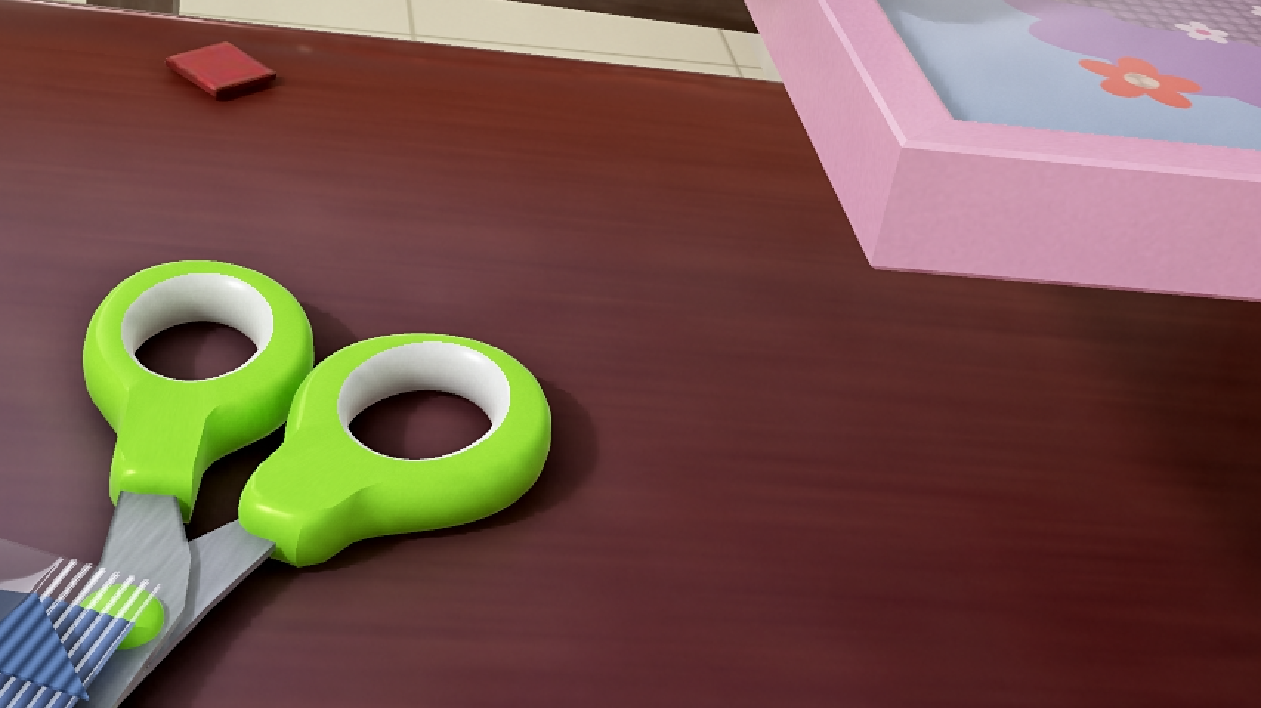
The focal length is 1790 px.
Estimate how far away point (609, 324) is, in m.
0.29
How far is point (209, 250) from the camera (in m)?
0.29
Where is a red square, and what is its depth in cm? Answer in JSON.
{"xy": [234, 71], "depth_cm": 33.3}
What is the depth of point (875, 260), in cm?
16.4
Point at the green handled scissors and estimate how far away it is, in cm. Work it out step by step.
Location: (314, 479)
Opposite edges: (109, 483), (522, 495)
Apparent span = √((522 − 109)² + (495 − 483)²) = 413 px
Actual span ≈ 5.4 cm
Distance = focal length × actual span / apparent span = 1790 × 5.4 / 413 = 23.4 cm
